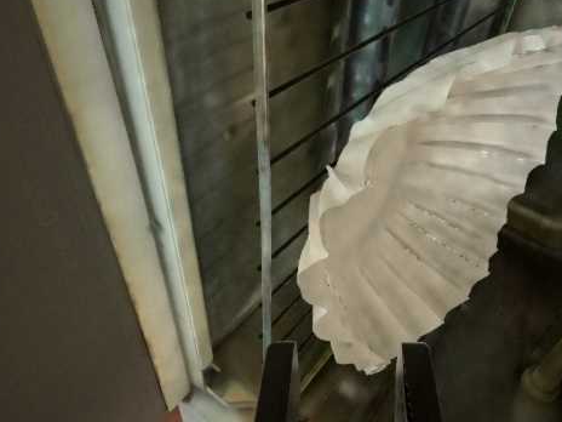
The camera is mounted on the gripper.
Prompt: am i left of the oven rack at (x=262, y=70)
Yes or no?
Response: No.

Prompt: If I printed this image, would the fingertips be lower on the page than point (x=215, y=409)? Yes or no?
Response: No.

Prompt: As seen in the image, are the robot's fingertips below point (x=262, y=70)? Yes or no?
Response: Yes.

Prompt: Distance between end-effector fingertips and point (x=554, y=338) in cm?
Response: Roughly 20.9 centimeters.

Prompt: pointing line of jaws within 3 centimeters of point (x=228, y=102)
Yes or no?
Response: No.

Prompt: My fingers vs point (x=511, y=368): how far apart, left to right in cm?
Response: Approximately 9.2 centimeters right.

